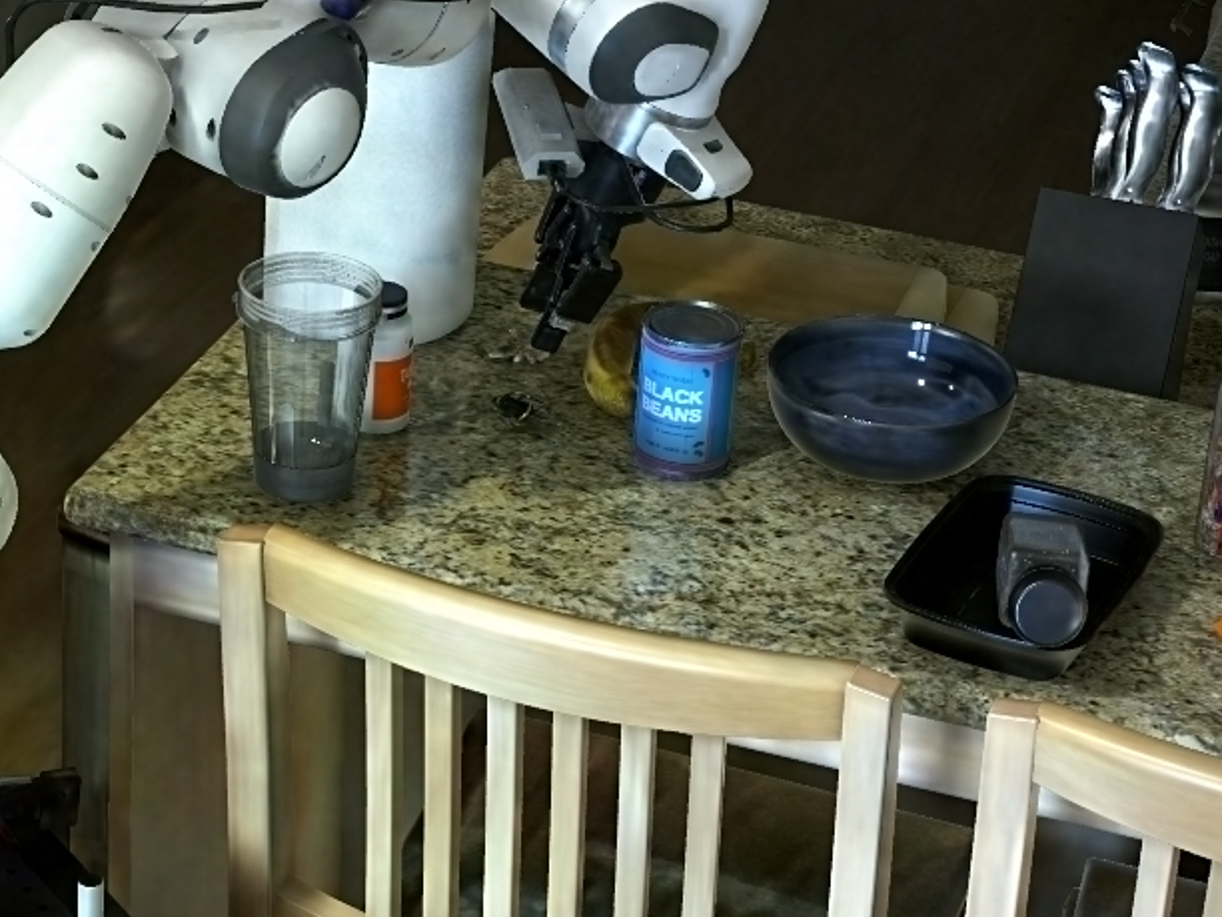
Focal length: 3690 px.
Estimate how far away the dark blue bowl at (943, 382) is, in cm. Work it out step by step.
Real size ~ 17.8 cm
Edges: (771, 399), (1014, 399)
Size in the image = 1014 - 771 = 243 px
Depth = focal length * real size / size in the image = 3690 * 17.8 / 243 = 270.3 cm
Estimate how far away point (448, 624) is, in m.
2.38
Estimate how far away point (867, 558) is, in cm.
262.0
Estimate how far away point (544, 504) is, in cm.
265.2
